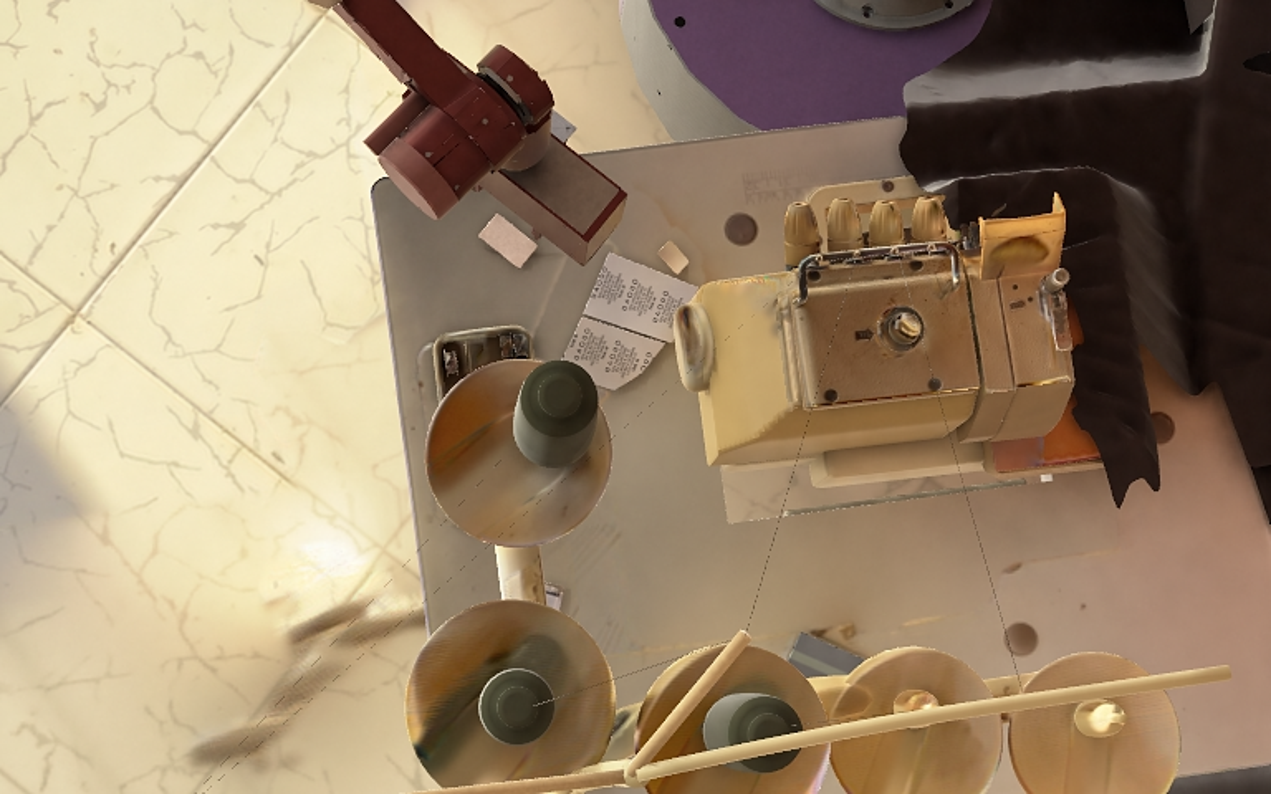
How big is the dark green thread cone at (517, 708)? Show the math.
Real size ≈ 4.6 cm
Edge pixels: (517, 668), (517, 746)
Apparent size = 746 - 668 = 78 px
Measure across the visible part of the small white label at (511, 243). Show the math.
Real size ≈ 4.2 cm
Edge pixels: (488, 225), (529, 257)
Apparent size = √((529 - 488)² + (257 - 225)²) = 52 px
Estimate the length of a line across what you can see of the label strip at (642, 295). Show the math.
Real size ≈ 5.1 cm
Edge pixels: (630, 328), (652, 269)
Apparent size = √((652 - 630)² + (328 - 269)²) = 63 px
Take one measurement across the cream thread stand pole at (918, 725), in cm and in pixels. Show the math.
Real size ≈ 32.0 cm
Edge pixels: (624, 774), (1231, 673)
Apparent size = √((1231 - 624)² + (774 - 673)²) = 615 px
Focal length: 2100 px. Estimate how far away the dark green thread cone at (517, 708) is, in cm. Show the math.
Distance from the camera = focal length × real size / apparent size = 2100 × 4.6 / 78 = 123.8 cm
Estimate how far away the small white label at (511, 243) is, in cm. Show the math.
Distance from the camera = focal length × real size / apparent size = 2100 × 4.2 / 52 = 169.6 cm
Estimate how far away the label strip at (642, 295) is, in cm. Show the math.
Distance from the camera = focal length × real size / apparent size = 2100 × 5.1 / 63 = 170.0 cm
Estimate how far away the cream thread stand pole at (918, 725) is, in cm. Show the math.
Distance from the camera = focal length × real size / apparent size = 2100 × 32.0 / 615 = 109.3 cm
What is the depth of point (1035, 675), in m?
1.46
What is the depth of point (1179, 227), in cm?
168.5
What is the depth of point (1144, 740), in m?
1.45
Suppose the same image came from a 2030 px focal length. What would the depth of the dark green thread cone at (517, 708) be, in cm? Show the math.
Distance from the camera = focal length × real size / apparent size = 2030 × 4.6 / 78 = 119.7 cm
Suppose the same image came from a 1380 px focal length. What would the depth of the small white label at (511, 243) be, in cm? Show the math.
Distance from the camera = focal length × real size / apparent size = 1380 × 4.2 / 52 = 111.5 cm
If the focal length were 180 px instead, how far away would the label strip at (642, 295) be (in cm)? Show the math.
Distance from the camera = focal length × real size / apparent size = 180 × 5.1 / 63 = 14.6 cm
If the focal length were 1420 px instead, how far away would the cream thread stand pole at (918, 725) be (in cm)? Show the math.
Distance from the camera = focal length × real size / apparent size = 1420 × 32.0 / 615 = 73.9 cm
